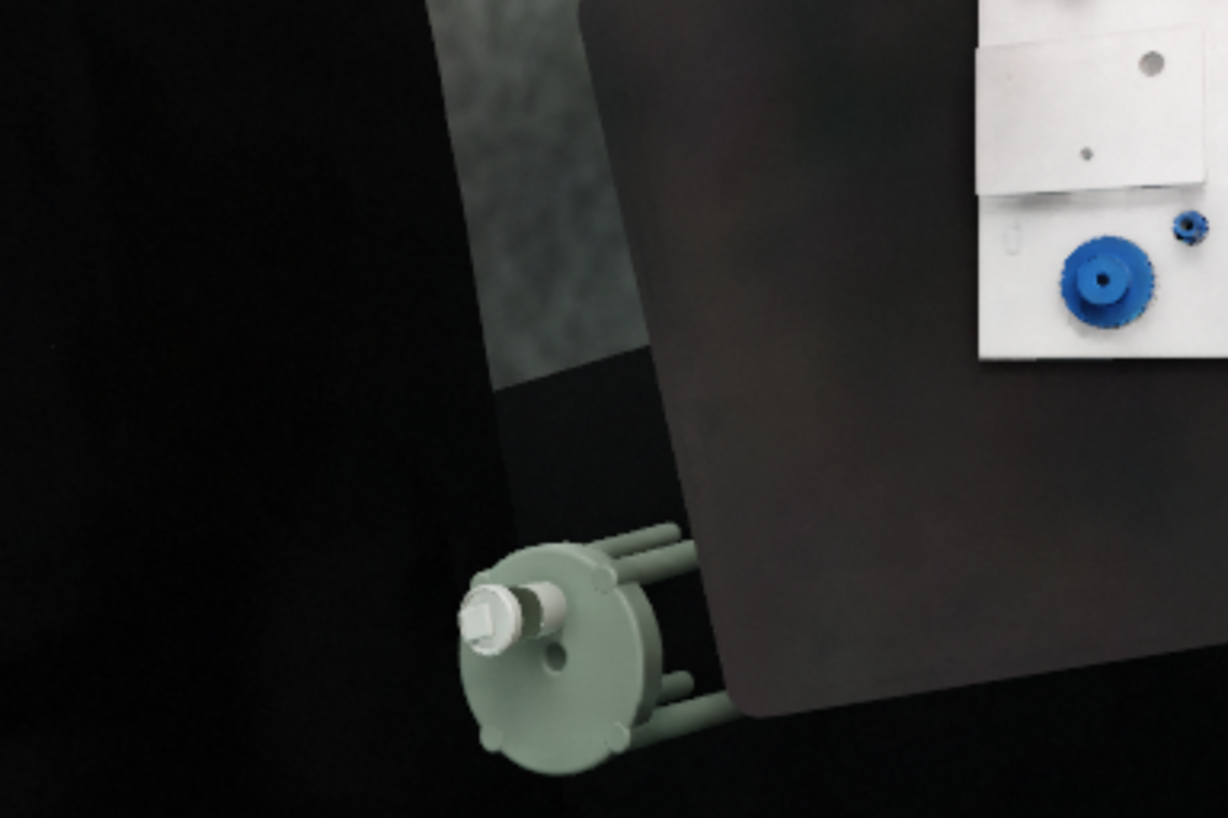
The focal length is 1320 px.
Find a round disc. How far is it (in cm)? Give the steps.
Location: (612, 669)
Edge pixels: (557, 543), (619, 753)
Span in pixels = sqrt((619 - 557)^2 + (753 - 543)^2) = 219 px
True span: about 22.3 cm
Depth = focal length * true span / span in pixels = 1320 * 22.3 / 219 = 134.4 cm
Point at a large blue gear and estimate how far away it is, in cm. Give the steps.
Location: (1120, 257)
Edge pixels: (1074, 315), (1141, 249)
Span in pixels = sqrt((1141 - 1074)^2 + (315 - 249)^2) = 94 px
True span: about 6.1 cm
Depth = focal length * true span / span in pixels = 1320 * 6.1 / 94 = 85.7 cm
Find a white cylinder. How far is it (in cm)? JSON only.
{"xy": [535, 615], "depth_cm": 134.0}
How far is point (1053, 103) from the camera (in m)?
0.90
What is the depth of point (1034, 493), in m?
0.90
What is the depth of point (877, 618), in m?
0.95
